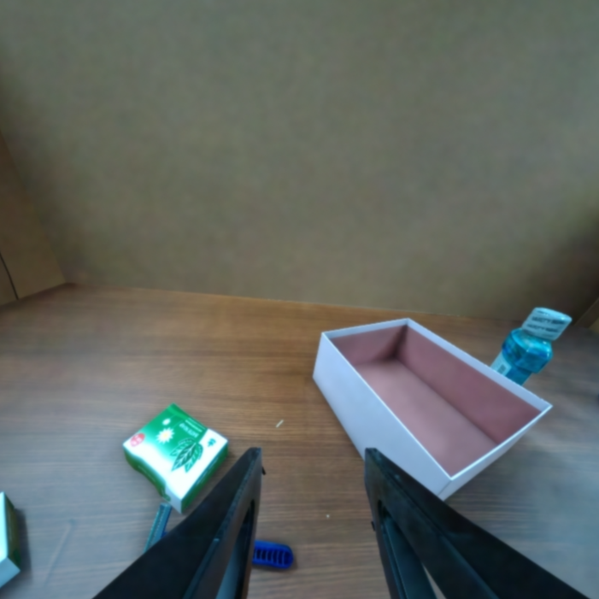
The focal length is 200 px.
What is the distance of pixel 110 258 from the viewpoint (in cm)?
49.7

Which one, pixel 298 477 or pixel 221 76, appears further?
pixel 221 76

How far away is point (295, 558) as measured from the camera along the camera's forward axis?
6.41 inches

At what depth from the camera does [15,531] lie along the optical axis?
14.8cm

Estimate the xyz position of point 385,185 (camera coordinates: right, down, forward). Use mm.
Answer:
(196, -260, 464)

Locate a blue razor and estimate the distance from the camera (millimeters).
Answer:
(279, 552), 162 millimeters

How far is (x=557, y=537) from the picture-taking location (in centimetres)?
20.0

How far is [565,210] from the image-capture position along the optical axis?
52.0 centimetres

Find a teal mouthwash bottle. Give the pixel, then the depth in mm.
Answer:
[531, 359], 260 mm

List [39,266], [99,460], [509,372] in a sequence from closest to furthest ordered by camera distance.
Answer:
[99,460] → [509,372] → [39,266]

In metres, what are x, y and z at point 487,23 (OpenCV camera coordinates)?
(0.328, -0.483, 0.360)

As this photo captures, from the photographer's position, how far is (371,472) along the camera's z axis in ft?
0.22

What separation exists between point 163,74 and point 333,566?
715 mm

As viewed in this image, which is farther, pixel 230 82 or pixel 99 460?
pixel 230 82

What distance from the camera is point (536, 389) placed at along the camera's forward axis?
386mm

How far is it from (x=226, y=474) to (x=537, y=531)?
343 mm

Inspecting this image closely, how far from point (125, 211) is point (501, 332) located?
1.02 metres

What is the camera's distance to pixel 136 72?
0.35 metres

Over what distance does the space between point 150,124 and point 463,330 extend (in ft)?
2.88
